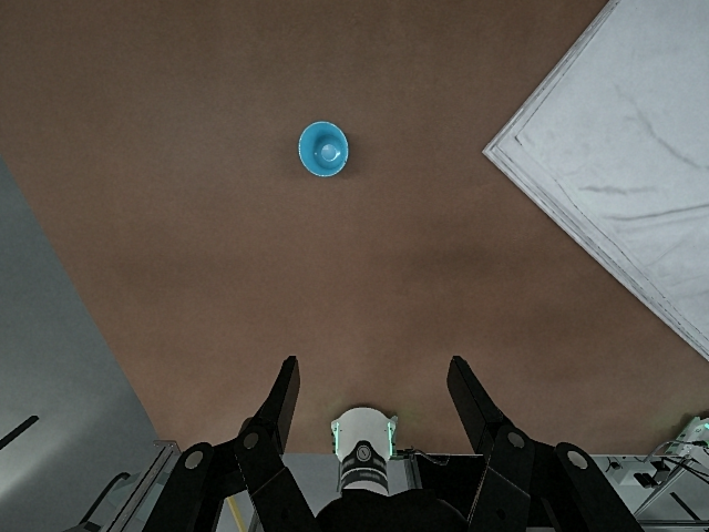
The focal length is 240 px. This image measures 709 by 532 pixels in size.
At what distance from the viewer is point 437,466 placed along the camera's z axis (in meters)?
1.05

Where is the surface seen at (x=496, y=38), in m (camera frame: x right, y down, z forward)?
(0.220, -0.352, 0.365)

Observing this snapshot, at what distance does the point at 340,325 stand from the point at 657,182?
2.231 ft

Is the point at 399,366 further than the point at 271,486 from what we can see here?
Yes

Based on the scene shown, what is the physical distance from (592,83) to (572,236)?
10.32 inches

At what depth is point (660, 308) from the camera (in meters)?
0.54

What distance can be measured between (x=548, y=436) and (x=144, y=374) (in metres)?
1.22

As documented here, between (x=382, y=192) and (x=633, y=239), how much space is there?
20.33 inches

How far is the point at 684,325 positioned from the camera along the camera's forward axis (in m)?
0.56

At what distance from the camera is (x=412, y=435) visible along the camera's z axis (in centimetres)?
74.6

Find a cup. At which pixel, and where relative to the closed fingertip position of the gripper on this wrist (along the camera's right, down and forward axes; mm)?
[315, 154], offset (-82, -256, 277)

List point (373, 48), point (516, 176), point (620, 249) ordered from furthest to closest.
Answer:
point (620, 249) → point (516, 176) → point (373, 48)

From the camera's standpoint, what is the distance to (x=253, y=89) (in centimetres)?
39.3

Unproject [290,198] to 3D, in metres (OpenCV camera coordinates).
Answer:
(-0.125, -0.132, 0.463)

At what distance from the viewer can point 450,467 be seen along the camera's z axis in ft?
3.44

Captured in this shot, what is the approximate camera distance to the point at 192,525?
2.82 inches

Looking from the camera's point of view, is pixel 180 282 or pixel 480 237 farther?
pixel 180 282

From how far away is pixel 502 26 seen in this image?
0.36m
